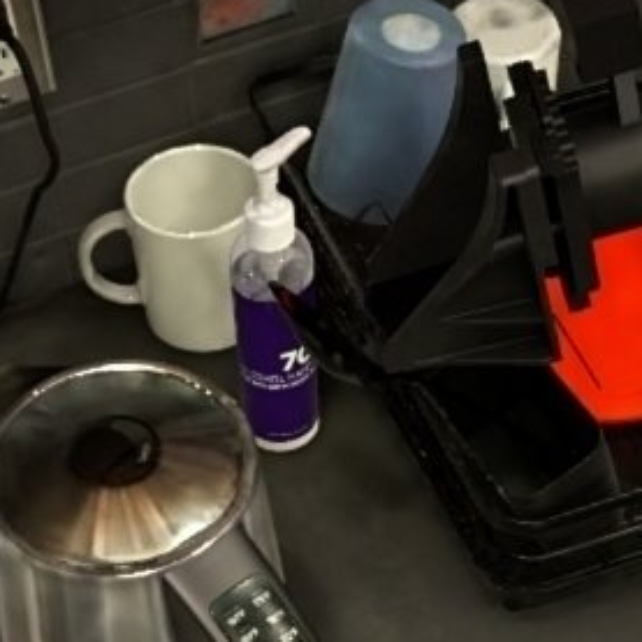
What distance separates the spot at column 610, row 506 from the camera? (in cm)
72.2 centimeters.

At what distance from the camera does the silver electric kettle at column 110, row 555 appear? (in cm)
56.5 centimeters.

From the camera, how far is the spot at column 260, row 566? (in cm)
57.4 centimeters.

